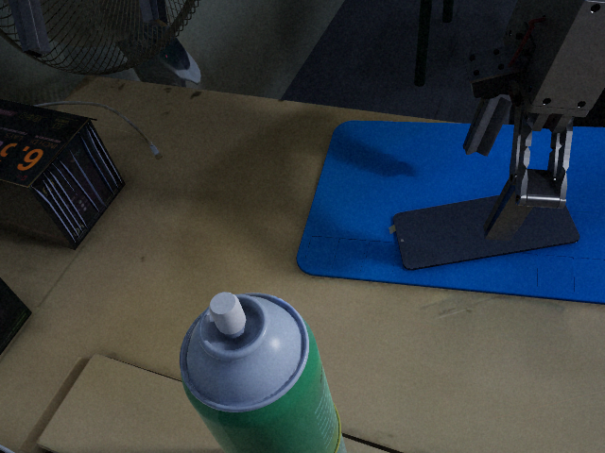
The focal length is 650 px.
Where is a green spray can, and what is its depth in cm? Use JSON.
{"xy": [238, 345], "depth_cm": 28.2}
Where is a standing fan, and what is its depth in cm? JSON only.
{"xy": [152, 65], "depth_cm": 102.9}
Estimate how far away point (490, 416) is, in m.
0.473
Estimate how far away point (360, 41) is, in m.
2.049
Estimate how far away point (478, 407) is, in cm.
47.8
